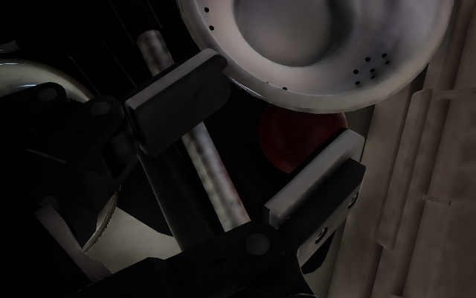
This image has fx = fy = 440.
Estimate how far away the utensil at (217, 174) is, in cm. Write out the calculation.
Actual span ≈ 1.0 cm
Edges: (202, 182), (226, 171)
Span in the image = √((226 - 202)² + (182 - 171)²) = 26 px
Depth = focal length × actual span / span in the image = 440 × 1.0 / 26 = 16.9 cm
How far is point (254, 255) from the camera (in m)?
0.096
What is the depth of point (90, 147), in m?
0.117
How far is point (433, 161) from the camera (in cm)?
15.9
